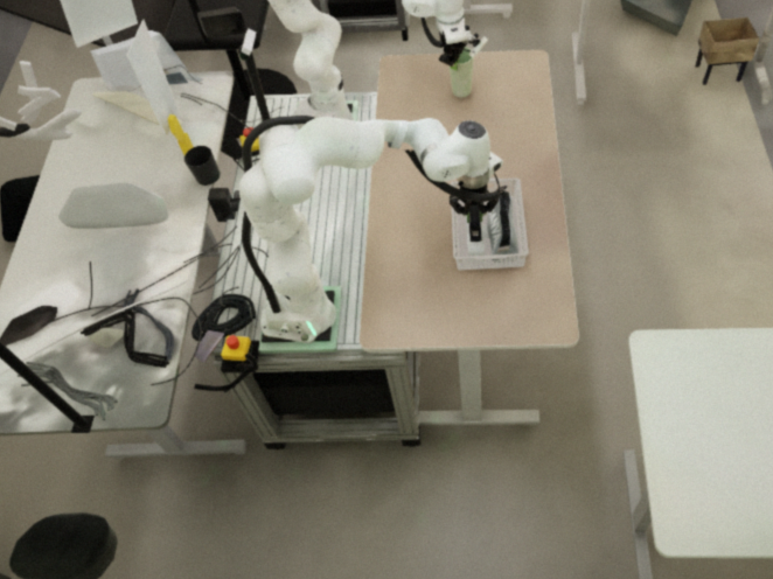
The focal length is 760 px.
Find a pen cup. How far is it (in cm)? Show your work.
Pixel: (197, 162)
Opposite edges: (193, 147), (212, 184)
Apparent span = √((212 - 193)² + (184 - 147)²) = 42 px
Real span ≈ 13.1 cm
Depth = focal length · real span / apparent span = 760 · 13.1 / 42 = 237.0 cm
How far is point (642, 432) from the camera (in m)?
1.925
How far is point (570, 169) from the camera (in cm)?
359.1
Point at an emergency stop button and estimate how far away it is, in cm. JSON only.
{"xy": [241, 349], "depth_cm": 219.5}
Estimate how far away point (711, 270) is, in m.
3.236
